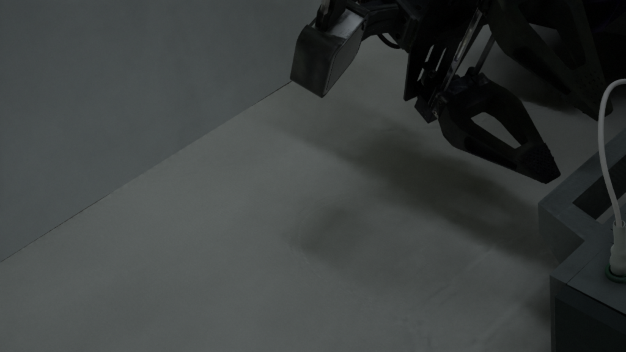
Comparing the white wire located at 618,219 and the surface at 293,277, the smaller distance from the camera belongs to the white wire located at 618,219.
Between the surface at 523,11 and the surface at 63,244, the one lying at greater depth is the surface at 63,244.
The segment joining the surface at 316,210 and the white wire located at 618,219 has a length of 27.4 centimetres.
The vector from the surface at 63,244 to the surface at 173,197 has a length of 9.5 centimetres.
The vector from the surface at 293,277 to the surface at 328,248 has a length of 3.5 centimetres.
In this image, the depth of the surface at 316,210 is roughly 57.6 centimetres.
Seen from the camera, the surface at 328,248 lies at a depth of 53.9 centimetres.
